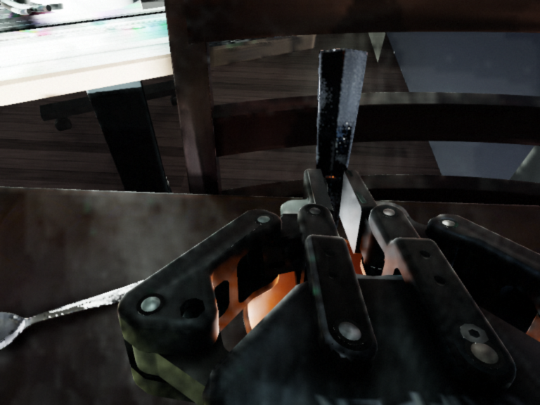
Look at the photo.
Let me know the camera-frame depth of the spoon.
23.3 cm

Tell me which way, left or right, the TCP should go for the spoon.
Left

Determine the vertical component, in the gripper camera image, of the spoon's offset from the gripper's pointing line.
Down by 11.2 cm

